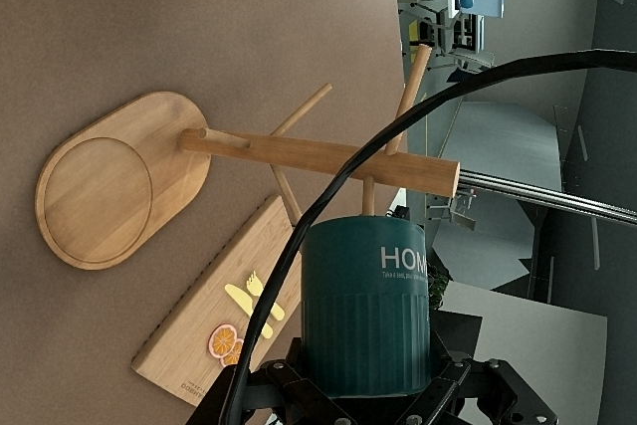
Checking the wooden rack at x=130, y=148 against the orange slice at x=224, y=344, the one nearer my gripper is the wooden rack.
